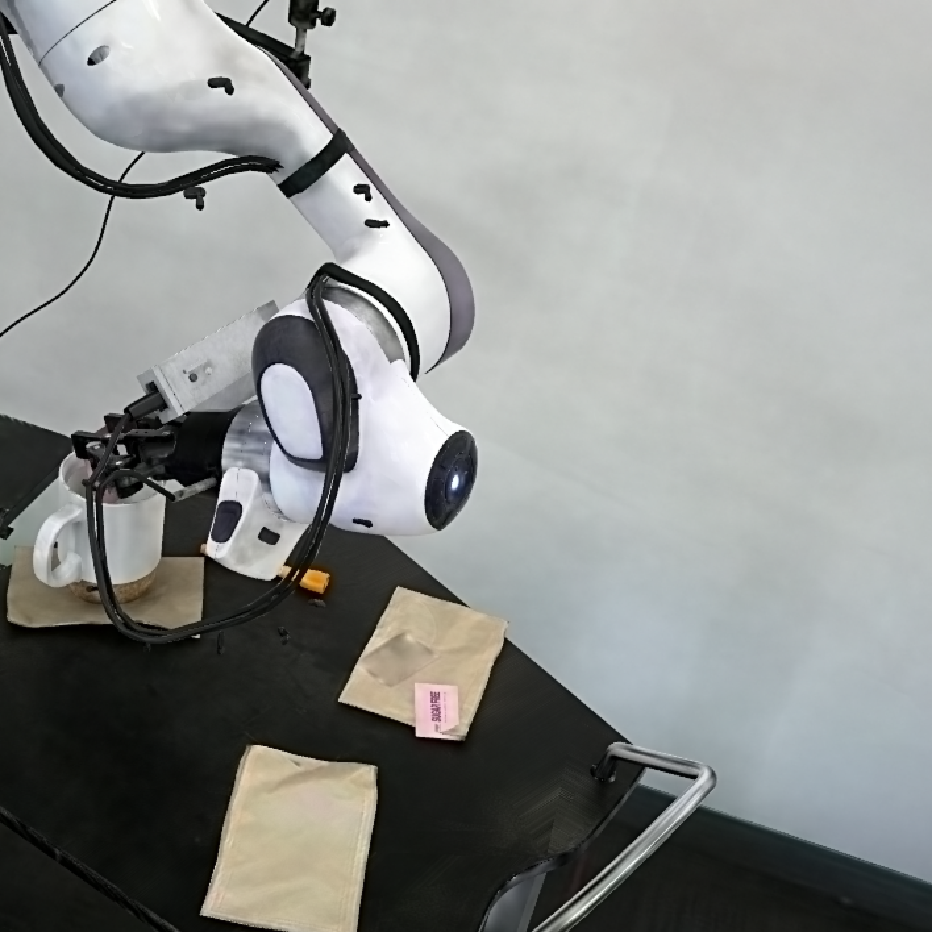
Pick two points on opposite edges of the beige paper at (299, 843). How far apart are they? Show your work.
Physical size ≈ 10.7 cm
Edges: (222, 829), (367, 856)
Size in pixels = √((367 − 222)² + (856 − 829)²) = 147 px
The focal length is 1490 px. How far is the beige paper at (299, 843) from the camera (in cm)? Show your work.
Distance = focal length × physical size ÷ size in pixels = 1490 × 10.7 ÷ 147 = 108.5 cm
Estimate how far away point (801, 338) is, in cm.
190.9
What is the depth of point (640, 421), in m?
2.05
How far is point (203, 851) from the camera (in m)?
1.06
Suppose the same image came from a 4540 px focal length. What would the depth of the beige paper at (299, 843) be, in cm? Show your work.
Distance = focal length × physical size ÷ size in pixels = 4540 × 10.7 ÷ 147 = 330.5 cm
